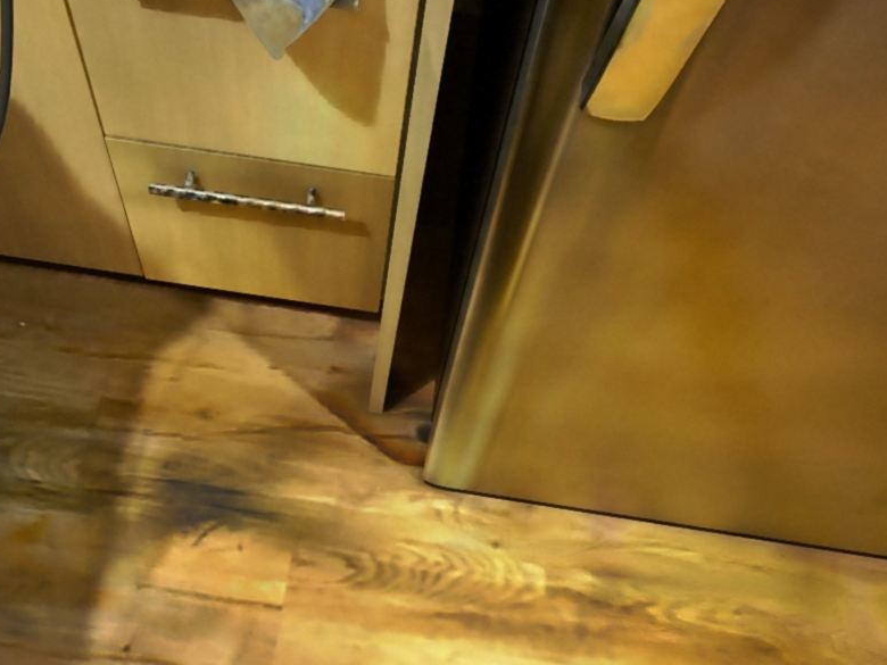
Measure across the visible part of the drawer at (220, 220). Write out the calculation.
True size ≈ 29.6 cm
Edge pixels: (123, 206), (386, 244)
Size in pixels = sqrt((386 - 123)^2 + (244 - 206)^2) = 266 px
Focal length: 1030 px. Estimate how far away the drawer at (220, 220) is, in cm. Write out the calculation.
Distance = focal length * true size / size in pixels = 1030 * 29.6 / 266 = 114.6 cm
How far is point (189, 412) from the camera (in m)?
1.322
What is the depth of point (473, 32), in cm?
164.3
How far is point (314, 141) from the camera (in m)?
0.995
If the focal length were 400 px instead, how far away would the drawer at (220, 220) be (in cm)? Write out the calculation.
Distance = focal length * true size / size in pixels = 400 * 29.6 / 266 = 44.5 cm
